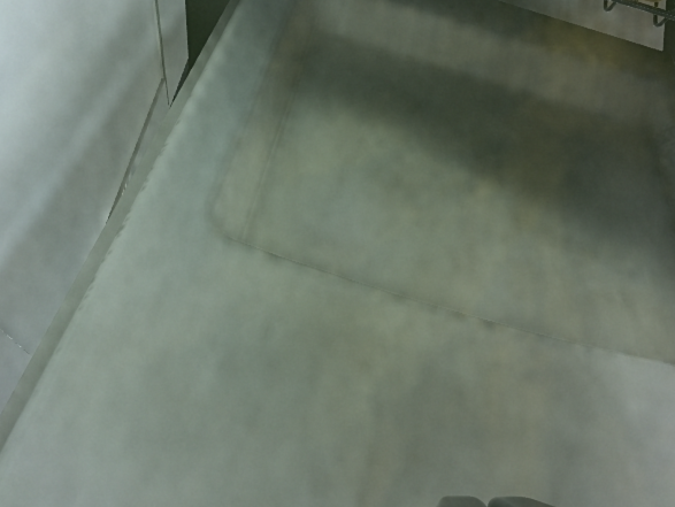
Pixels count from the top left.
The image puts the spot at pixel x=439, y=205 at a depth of 46.5 cm.
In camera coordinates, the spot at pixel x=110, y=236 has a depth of 39.3 cm.
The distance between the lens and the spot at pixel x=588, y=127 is 58.1 cm.
